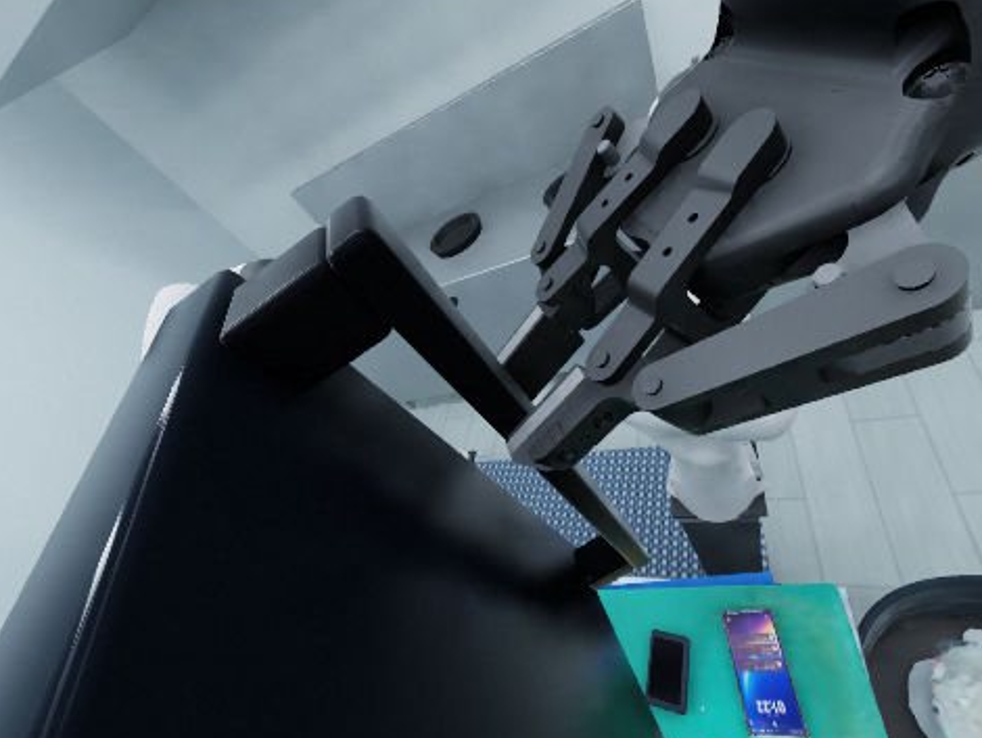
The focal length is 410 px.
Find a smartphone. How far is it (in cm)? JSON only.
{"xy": [744, 640], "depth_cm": 65.1}
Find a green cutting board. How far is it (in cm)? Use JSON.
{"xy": [822, 663], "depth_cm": 60.6}
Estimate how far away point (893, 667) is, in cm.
88.8
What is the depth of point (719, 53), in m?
0.113
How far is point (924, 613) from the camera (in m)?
0.919
